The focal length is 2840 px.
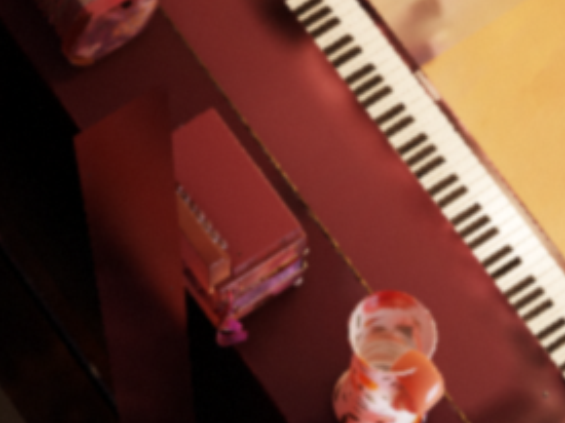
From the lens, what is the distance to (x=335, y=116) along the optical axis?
4.519m

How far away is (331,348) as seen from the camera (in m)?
4.373

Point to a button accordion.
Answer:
(253, 257)

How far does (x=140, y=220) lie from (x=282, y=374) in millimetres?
533

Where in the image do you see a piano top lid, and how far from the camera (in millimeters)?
(266,68), 4549 millimeters

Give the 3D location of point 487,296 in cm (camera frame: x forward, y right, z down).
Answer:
(440.5, 31.9, 13.2)

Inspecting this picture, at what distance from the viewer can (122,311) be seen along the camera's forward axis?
417.7cm

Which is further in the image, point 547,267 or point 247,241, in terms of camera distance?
point 547,267

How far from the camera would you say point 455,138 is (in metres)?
5.108

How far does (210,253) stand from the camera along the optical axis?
4.121 meters

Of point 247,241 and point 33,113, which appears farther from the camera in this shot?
point 33,113

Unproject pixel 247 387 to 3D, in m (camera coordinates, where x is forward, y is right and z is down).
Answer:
(4.522, -0.056, 0.279)

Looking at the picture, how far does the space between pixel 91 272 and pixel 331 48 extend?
607 millimetres

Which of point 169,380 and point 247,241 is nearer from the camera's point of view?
point 247,241

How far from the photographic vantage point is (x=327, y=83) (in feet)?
14.896

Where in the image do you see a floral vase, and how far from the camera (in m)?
[395,356], 4.259 m

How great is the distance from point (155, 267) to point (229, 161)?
0.228 metres

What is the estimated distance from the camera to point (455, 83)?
5.973 meters

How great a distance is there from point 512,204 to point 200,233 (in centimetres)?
108.9

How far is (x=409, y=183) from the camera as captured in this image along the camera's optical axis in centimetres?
447.6
